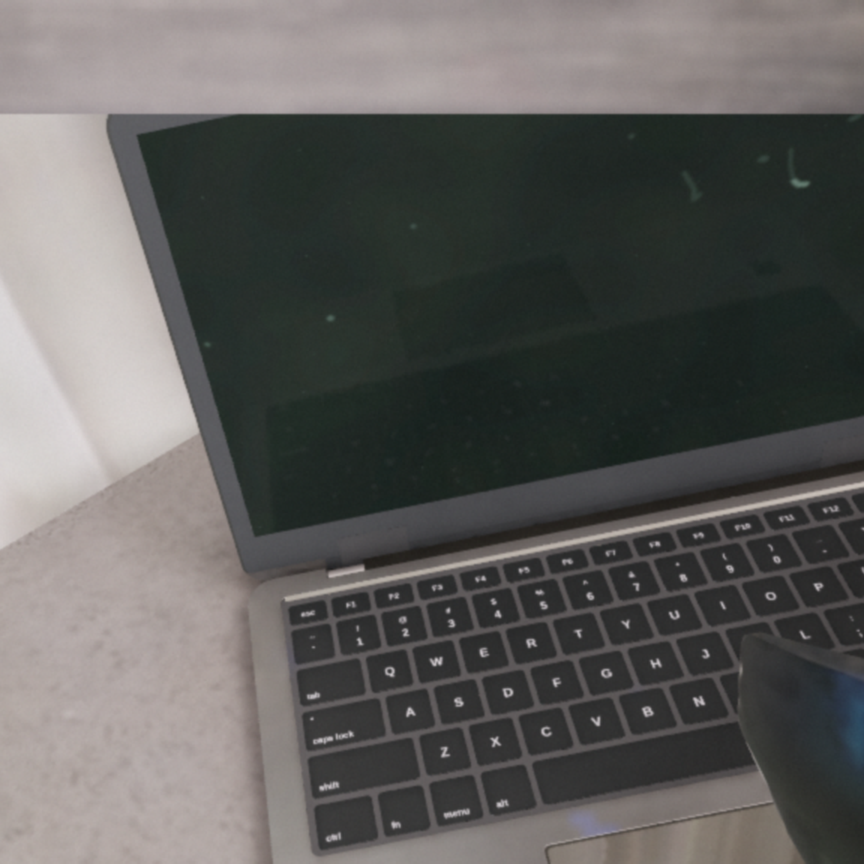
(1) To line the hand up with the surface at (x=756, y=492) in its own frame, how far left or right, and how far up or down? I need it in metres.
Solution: 0.175 right, 0.059 down
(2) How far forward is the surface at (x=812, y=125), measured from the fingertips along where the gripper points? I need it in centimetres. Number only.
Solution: 25.0
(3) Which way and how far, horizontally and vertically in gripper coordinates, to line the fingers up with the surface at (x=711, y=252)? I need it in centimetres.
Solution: 13.3 right, 3.6 up
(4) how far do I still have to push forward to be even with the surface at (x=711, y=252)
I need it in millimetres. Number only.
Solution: 269
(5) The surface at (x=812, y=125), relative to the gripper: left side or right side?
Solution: right
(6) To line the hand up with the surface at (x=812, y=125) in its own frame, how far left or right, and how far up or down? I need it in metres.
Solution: 0.154 right, 0.077 up
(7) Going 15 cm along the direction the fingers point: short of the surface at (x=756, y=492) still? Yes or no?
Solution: Yes
